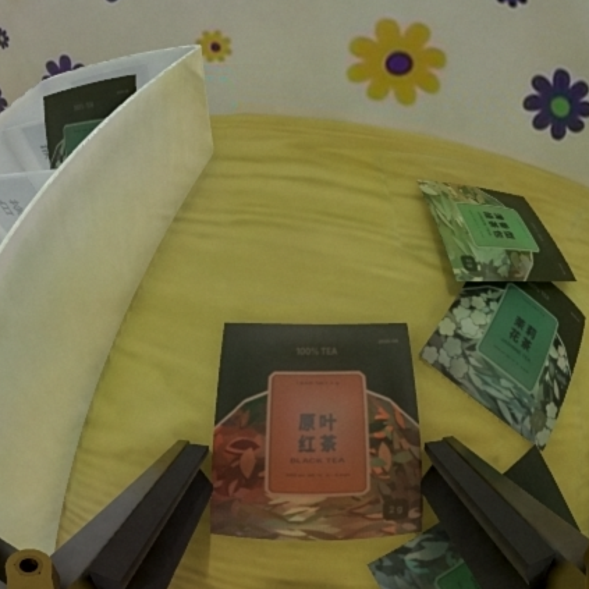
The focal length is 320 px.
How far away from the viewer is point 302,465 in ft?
0.341

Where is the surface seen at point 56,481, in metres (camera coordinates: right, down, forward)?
(-0.100, 0.079, 0.092)

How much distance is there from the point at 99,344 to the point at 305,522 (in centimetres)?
11.1

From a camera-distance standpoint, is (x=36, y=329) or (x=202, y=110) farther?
(x=202, y=110)

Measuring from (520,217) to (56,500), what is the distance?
28.7 centimetres

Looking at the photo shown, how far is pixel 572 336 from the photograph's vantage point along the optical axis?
0.408 ft

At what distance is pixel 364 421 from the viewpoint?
111 mm

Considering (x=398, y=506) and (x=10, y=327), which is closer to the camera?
(x=10, y=327)

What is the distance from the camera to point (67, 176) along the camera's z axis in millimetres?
85

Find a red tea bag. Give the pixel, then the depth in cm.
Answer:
(286, 412), 11.4 cm

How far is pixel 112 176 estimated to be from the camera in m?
0.109

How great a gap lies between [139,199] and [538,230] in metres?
0.227

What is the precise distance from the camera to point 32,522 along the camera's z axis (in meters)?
0.073

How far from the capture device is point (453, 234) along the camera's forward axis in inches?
5.95

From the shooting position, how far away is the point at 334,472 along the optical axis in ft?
0.336

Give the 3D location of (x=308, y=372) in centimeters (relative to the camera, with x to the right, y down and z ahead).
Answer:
(0.5, 3.1, 12.3)

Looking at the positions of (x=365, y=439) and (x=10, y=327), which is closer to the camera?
(x=10, y=327)

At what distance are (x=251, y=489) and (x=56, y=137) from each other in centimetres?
21.0
